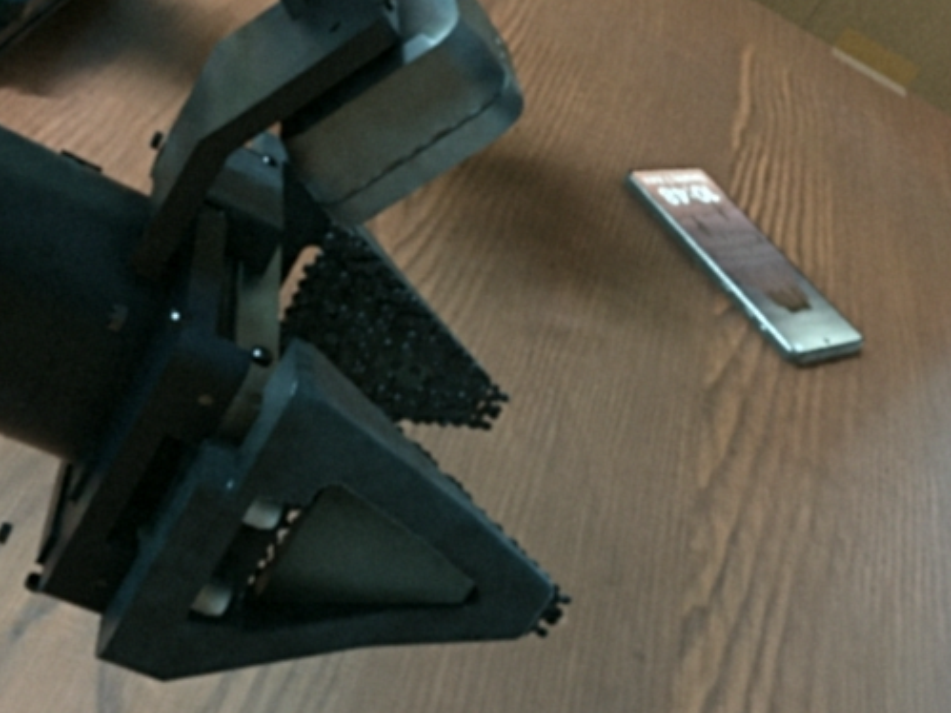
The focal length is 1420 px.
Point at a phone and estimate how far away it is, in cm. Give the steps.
Pixel: (755, 271)
Endpoints: (654, 169), (831, 356)
Span in the image = sqrt((831 - 654)^2 + (356 - 169)^2) = 257 px
Real span: about 16.5 cm
Depth = focal length * real span / span in the image = 1420 * 16.5 / 257 = 91.2 cm
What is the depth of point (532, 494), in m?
0.626
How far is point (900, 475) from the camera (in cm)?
78.2
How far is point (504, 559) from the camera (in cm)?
27.7
